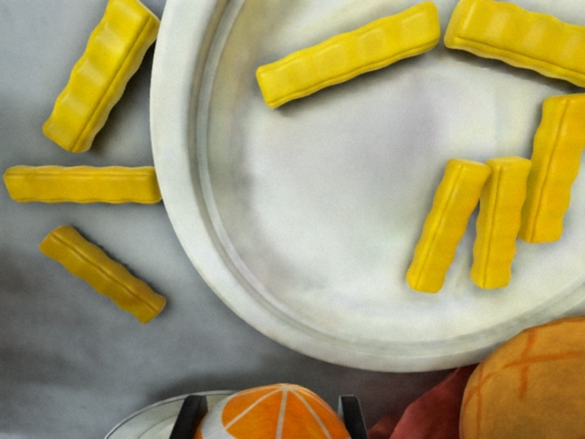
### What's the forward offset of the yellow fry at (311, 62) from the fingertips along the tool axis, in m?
The yellow fry at (311, 62) is 0.011m ahead.

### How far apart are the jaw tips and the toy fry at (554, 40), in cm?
Around 15.1cm to the toy fry at (554, 40).

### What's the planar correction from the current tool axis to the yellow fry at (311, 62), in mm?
Move 13mm to the right and 121mm up.

